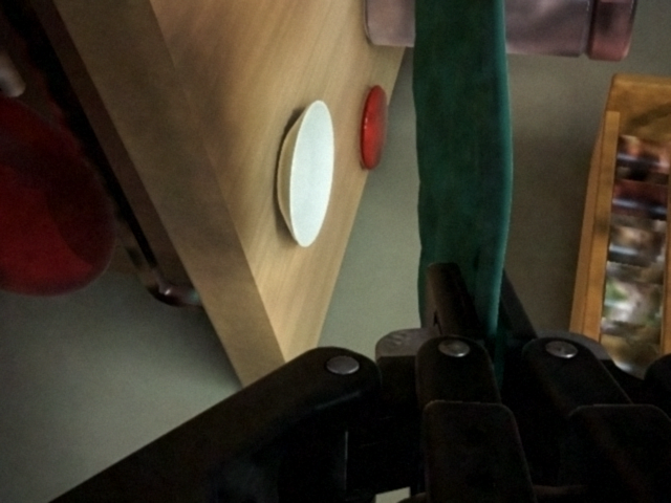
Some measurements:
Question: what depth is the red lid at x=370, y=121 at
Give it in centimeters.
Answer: 66.1 centimeters from the camera.

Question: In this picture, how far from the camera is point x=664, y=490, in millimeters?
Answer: It's roughly 86 millimeters from the lens.

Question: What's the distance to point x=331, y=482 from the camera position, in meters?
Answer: I'd estimate 0.120 meters.

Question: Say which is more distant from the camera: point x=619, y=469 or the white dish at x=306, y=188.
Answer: The white dish at x=306, y=188 is deeper.

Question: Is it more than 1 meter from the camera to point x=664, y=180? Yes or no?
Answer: No.

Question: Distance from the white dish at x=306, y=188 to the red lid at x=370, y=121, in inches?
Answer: They're about 6.3 inches apart.

